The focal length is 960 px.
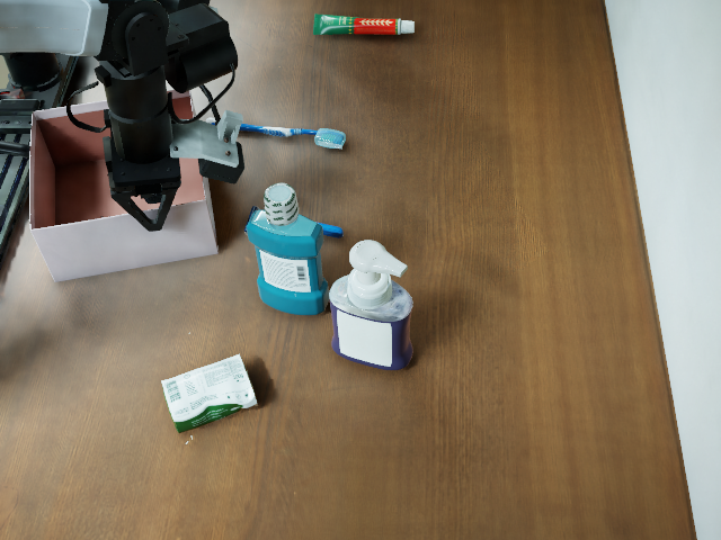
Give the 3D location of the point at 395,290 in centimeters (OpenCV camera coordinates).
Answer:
(3.5, 2.0, 94.1)

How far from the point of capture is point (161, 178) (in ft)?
3.09

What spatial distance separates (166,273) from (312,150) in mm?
254

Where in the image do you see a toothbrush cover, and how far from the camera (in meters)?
(327, 141), 1.206 meters

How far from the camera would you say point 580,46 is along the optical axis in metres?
1.33

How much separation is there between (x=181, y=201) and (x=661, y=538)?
2.153ft

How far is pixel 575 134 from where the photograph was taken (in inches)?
48.00

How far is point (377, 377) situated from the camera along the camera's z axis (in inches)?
39.45

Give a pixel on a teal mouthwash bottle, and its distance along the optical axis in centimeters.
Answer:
(303, 287), 101.7 centimeters

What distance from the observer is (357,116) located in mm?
1253

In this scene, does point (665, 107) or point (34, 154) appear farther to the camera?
point (34, 154)

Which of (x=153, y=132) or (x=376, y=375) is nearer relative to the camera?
(x=153, y=132)

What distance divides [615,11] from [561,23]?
3.18 inches

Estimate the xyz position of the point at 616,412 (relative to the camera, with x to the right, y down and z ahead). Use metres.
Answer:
(0.258, 0.143, 0.967)

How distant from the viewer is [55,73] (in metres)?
1.26

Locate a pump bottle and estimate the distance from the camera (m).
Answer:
(368, 334), 0.958 m

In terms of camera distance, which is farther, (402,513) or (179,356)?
(179,356)

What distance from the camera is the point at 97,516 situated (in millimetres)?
915

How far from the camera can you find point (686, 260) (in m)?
0.94

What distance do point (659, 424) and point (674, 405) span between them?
0.094 feet
